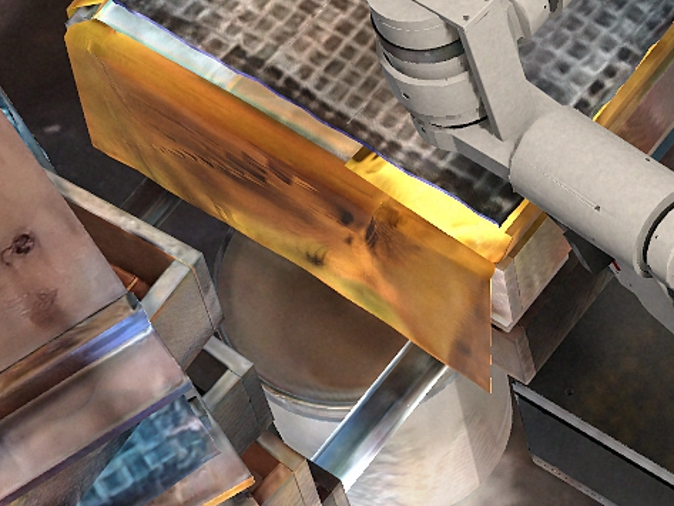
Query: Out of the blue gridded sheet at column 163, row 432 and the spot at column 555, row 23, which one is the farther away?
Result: spot at column 555, row 23
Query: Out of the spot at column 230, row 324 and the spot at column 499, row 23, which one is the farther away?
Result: spot at column 230, row 324
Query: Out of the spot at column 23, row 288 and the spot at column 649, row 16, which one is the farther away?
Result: spot at column 649, row 16
